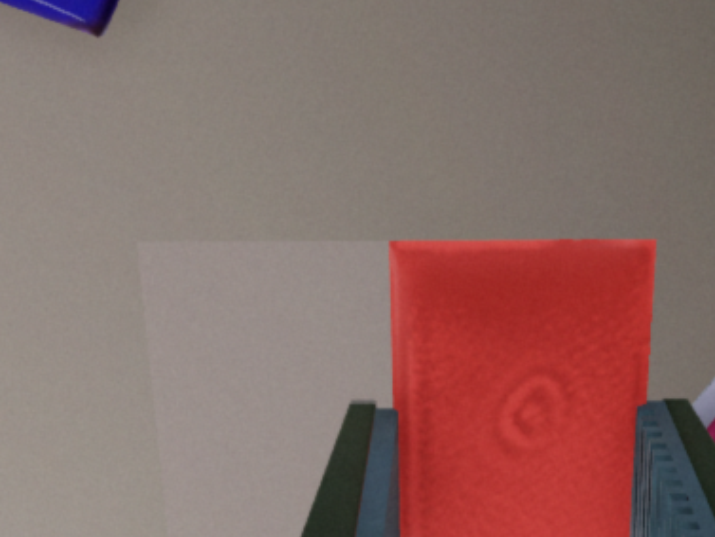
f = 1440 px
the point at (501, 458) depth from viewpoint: 19.2 centimetres.
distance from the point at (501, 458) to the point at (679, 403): 2.5 centimetres.
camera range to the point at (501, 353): 18.6 centimetres.
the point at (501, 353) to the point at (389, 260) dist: 1.9 centimetres.
